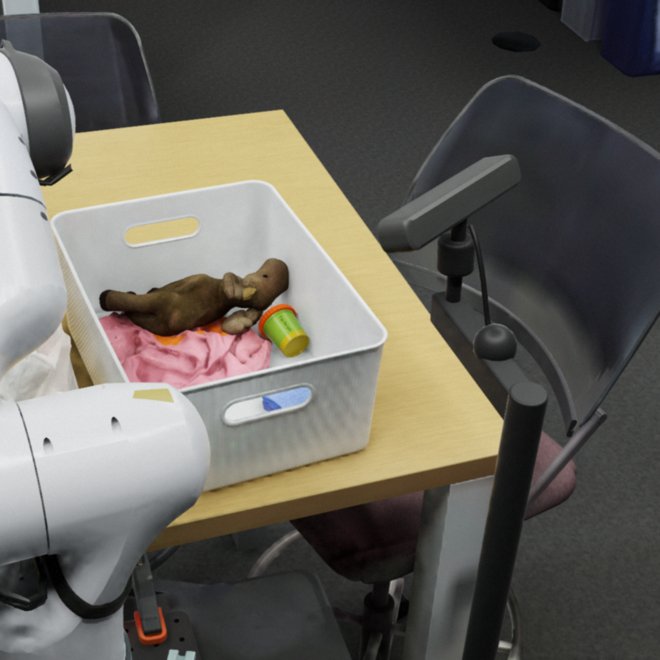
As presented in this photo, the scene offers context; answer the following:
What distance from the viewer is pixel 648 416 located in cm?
304.2

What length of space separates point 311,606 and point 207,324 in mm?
415

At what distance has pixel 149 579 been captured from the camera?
4.011 feet

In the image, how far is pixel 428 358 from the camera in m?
1.548

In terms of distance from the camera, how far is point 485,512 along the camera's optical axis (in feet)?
4.794

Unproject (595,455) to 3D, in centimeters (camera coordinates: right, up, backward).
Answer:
(63.7, -30.1, -291.7)

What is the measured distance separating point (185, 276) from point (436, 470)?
1.459 ft

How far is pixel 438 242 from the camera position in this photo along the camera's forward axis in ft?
3.500

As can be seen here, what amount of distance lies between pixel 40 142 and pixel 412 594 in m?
0.861

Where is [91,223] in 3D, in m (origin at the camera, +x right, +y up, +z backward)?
(-0.296, 0.132, -1.510)

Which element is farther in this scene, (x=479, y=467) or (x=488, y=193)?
(x=479, y=467)

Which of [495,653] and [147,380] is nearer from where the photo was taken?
[495,653]

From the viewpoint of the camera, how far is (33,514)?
31.80 inches

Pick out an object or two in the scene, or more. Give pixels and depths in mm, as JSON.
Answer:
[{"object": "green container", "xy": [285, 321], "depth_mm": 1517}, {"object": "moose toy", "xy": [191, 307], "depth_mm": 1493}]

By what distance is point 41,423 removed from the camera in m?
0.824

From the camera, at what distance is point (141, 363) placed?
4.821ft

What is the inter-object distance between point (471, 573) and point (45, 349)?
0.611 metres

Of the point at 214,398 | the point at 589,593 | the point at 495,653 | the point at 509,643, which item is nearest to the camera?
the point at 495,653
